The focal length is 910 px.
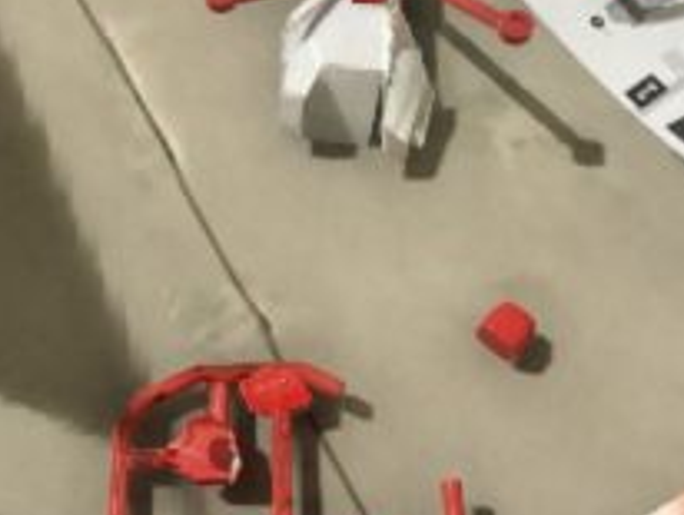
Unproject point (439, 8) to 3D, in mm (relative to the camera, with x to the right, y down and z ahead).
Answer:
(19, -47, 172)

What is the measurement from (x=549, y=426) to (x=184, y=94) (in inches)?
3.33

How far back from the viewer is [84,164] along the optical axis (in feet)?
0.513

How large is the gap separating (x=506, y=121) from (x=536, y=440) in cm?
5.6

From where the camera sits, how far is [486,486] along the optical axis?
137 millimetres

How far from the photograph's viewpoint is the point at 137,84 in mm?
163

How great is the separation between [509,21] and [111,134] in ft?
0.233

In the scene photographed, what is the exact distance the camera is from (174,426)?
0.455 ft

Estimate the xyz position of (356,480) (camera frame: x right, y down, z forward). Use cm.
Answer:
(0.2, 3.3, 13.6)

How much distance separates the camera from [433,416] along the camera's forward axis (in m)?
0.141

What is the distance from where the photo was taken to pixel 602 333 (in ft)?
0.481

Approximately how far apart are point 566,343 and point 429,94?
0.159ft

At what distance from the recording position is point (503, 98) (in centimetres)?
16.4

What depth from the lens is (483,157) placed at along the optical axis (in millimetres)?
159

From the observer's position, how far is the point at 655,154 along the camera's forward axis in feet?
0.525

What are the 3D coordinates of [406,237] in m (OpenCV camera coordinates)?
(0.011, -0.003, 0.152)
